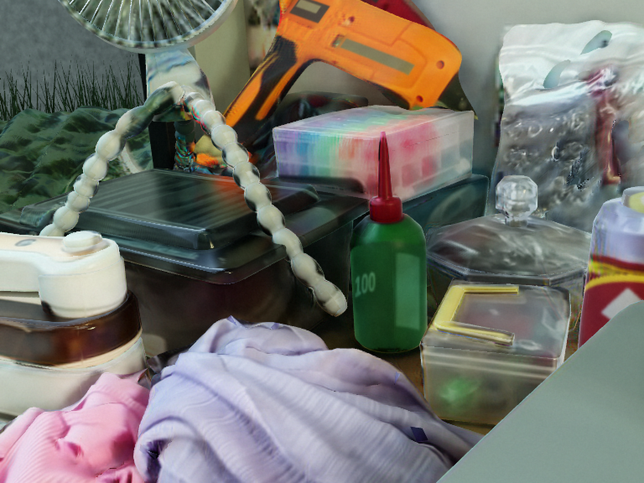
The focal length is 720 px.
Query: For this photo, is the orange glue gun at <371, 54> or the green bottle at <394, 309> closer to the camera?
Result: The green bottle
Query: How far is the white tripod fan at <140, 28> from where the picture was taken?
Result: Approximately 43 centimetres
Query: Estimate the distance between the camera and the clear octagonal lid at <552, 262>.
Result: Approximately 43 centimetres
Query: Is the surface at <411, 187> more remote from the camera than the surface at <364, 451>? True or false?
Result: True
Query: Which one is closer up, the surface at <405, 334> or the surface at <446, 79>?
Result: The surface at <405, 334>
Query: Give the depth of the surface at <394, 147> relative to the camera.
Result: Approximately 47 centimetres
